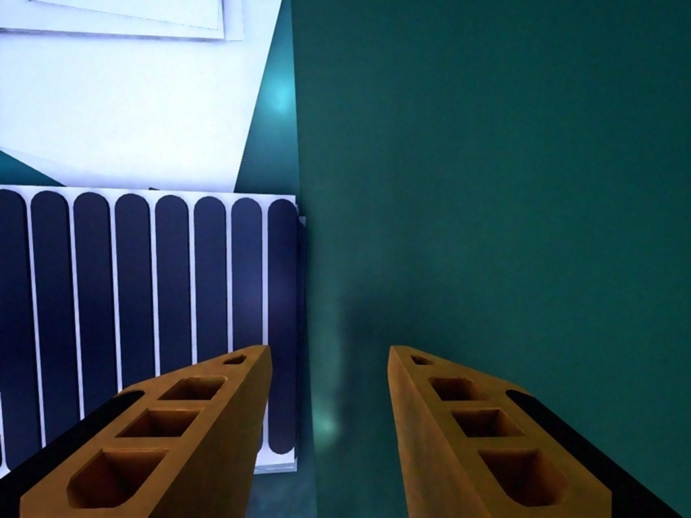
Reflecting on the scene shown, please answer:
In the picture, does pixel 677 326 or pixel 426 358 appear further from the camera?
pixel 677 326

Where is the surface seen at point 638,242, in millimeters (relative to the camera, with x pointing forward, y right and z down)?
(154, 158, -9)

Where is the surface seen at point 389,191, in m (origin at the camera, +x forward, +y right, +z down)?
(0.136, 0.021, -0.032)

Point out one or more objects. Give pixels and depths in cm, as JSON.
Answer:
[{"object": "black strip", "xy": [284, 246], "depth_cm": 12.3}]

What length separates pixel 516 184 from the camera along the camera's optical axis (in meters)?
0.143

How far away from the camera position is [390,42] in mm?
130

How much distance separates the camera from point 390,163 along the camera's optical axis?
0.442ft

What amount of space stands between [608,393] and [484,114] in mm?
167

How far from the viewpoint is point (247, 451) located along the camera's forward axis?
7.4 centimetres

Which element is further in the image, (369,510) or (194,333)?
(369,510)

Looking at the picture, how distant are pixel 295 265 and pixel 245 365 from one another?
5.5 cm

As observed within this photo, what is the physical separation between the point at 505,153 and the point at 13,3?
0.695 feet

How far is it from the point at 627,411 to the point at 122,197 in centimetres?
27.7

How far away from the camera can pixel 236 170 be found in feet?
0.408

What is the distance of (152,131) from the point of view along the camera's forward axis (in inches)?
4.70

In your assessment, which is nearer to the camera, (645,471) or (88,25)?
(88,25)

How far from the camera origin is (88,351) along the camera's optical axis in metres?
0.116

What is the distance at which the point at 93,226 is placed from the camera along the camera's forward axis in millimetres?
113
